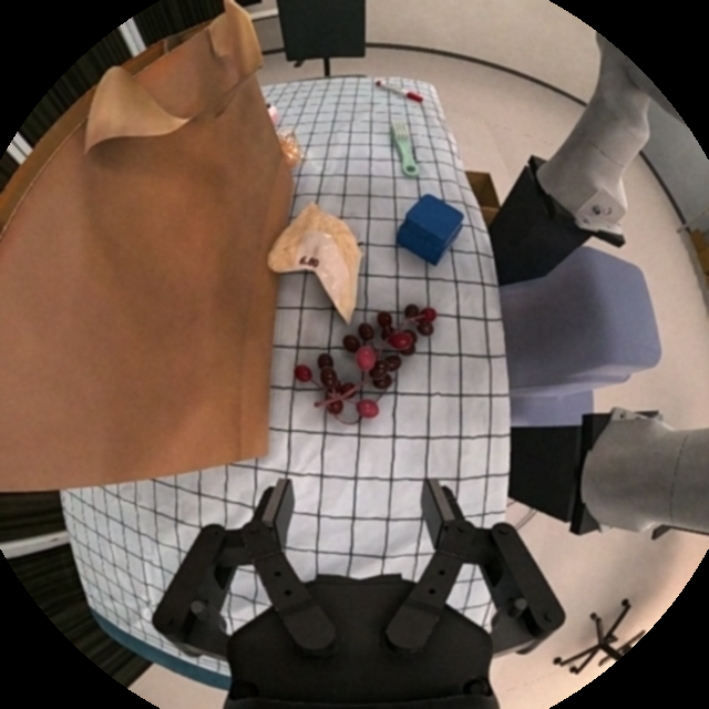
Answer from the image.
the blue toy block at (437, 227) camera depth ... 288 mm.
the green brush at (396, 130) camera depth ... 380 mm.
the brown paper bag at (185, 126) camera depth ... 96 mm.
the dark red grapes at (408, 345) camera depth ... 279 mm.
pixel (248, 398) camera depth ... 254 mm.
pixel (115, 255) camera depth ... 85 mm.
